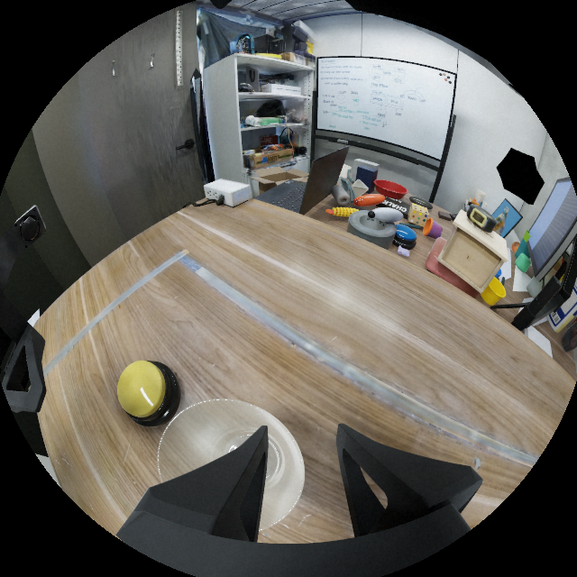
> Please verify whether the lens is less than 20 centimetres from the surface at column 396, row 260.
No
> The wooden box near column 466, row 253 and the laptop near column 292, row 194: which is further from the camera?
laptop
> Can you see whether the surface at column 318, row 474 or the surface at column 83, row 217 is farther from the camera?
surface at column 83, row 217
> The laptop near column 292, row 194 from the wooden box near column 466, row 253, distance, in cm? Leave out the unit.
60.1
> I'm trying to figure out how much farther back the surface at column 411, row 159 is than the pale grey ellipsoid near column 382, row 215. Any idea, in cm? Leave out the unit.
73.4
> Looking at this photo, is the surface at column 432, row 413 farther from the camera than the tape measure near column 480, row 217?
No
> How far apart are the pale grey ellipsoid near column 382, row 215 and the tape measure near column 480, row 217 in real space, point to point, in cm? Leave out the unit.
25.9
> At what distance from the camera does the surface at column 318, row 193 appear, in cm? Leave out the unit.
59.9
